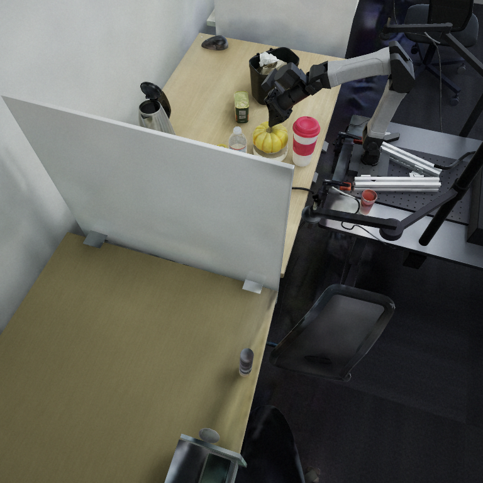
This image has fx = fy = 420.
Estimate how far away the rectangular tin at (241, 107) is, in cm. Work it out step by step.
True size ≈ 12.5 cm
Edges: (241, 91), (241, 123)
Apparent size = 123 - 91 = 32 px
Distance from the camera = focal length · true size / apparent size = 420 · 12.5 / 32 = 164.1 cm
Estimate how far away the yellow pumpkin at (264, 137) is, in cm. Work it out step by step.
True size ≈ 12.8 cm
Edges: (252, 137), (287, 137)
Apparent size = 287 - 252 = 35 px
Distance from the camera = focal length · true size / apparent size = 420 · 12.8 / 35 = 153.6 cm
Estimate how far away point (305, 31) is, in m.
1.921
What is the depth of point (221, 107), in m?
1.755
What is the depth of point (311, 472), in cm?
161.9
